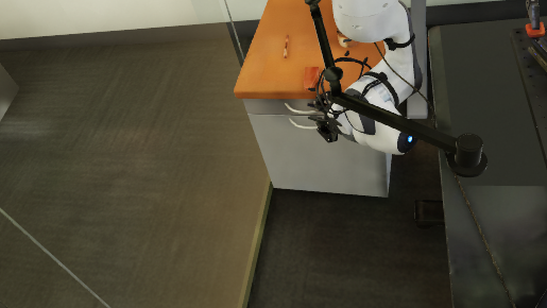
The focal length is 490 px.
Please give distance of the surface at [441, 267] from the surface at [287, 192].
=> 0.55 m.
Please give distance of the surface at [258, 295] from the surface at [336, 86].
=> 0.84 m.
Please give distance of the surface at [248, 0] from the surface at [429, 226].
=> 1.28 m.
